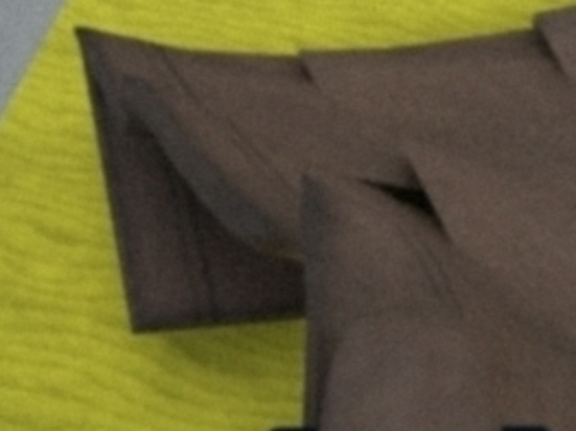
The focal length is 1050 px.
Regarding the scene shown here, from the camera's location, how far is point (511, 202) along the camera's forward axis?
21.6cm

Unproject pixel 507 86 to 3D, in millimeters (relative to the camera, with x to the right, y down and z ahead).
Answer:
(59, -34, 275)

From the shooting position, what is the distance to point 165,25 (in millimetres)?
322

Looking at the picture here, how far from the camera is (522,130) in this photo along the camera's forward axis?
254mm

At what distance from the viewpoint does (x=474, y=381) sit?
0.07m

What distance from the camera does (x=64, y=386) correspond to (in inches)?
10.51

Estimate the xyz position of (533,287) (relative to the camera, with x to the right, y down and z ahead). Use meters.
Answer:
(0.045, 0.013, 0.192)

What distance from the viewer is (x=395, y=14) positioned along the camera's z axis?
1.047 feet

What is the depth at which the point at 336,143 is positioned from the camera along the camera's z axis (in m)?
0.22

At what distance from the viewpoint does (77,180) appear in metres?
0.30

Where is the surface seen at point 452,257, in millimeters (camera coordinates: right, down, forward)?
(29, 7, 181)

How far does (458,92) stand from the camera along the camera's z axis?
26.9 cm
